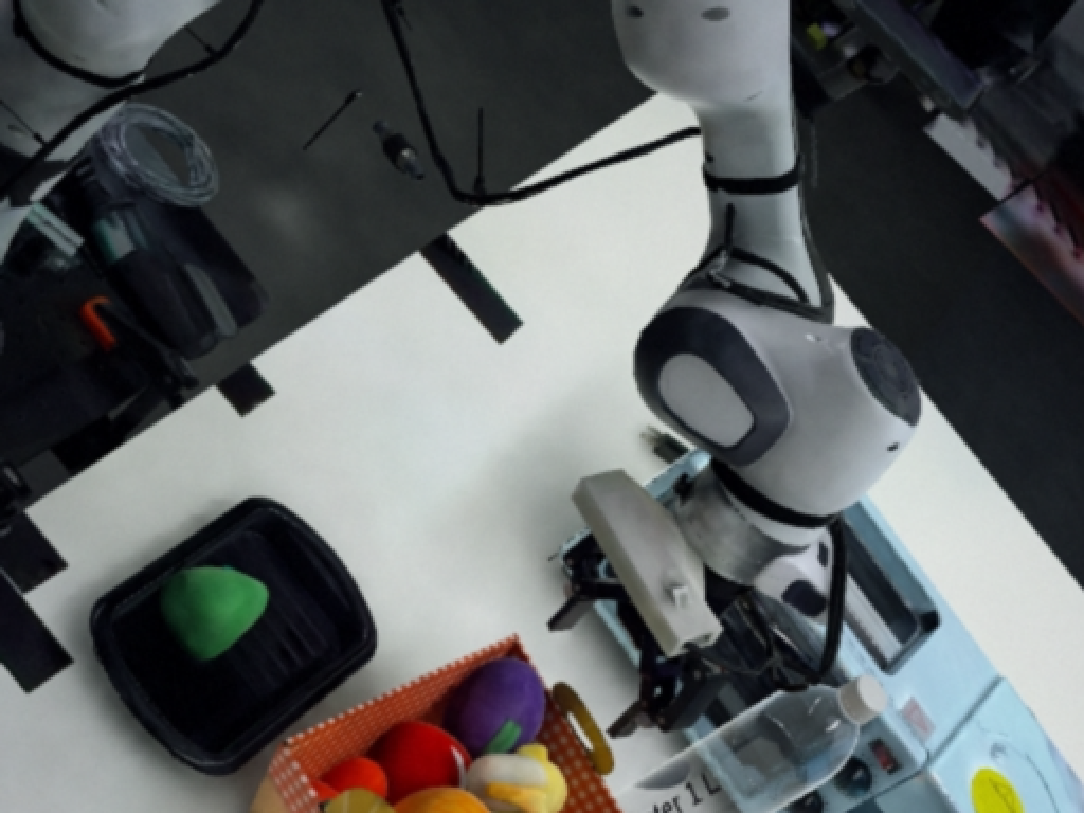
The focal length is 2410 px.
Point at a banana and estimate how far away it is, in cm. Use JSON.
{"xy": [515, 799], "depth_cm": 173.0}
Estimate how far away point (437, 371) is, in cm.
211.4
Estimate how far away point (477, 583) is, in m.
2.01
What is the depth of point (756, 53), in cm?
144.8
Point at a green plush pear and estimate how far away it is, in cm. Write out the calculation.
Pixel: (193, 619)
Edge pixels: (173, 639), (241, 571)
Size in the image = √((241 − 173)² + (639 − 571)²) = 96 px
Real size ≈ 6.7 cm
Depth = focal length × real size ÷ size in the image = 2410 × 6.7 ÷ 96 = 168.2 cm
